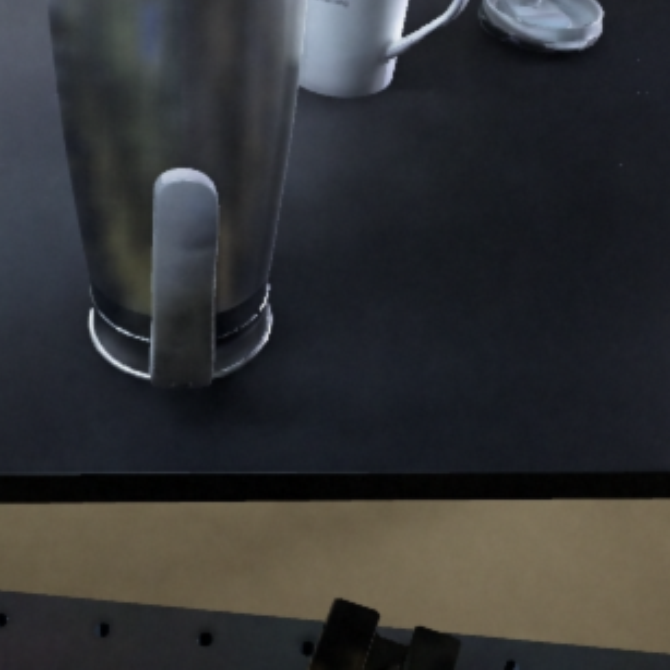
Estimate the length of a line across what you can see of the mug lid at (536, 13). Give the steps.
Physical size ≈ 8.8 cm
Edge pixels: (480, 2), (602, 26)
Size in the image = √((602 - 480)² + (26 - 2)²) = 124 px
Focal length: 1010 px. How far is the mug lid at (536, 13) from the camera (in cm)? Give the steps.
Distance from the camera = focal length · physical size / size in the image = 1010 · 8.8 / 124 = 71.7 cm
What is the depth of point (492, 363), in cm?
46.3
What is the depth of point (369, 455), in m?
0.414
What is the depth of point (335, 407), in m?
0.433
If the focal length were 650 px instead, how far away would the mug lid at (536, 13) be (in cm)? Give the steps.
Distance from the camera = focal length · physical size / size in the image = 650 · 8.8 / 124 = 46.1 cm
